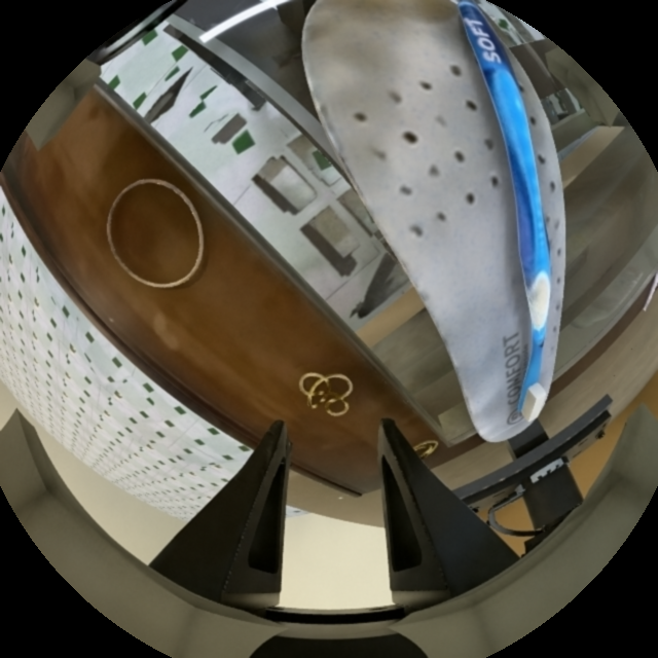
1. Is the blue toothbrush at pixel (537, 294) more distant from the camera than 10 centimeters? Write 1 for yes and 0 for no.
0
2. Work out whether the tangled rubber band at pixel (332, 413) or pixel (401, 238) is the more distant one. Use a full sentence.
In terms of distance to the camera, between the tangled rubber band at pixel (332, 413) and pixel (401, 238) the larger belongs to the tangled rubber band at pixel (332, 413).
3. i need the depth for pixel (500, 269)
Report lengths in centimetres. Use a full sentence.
In this image, the depth of pixel (500, 269) is roughly 7.4 centimeters.
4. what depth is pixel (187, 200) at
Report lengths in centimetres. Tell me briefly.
The z-distance from the camera to pixel (187, 200) is 6.6 centimeters.
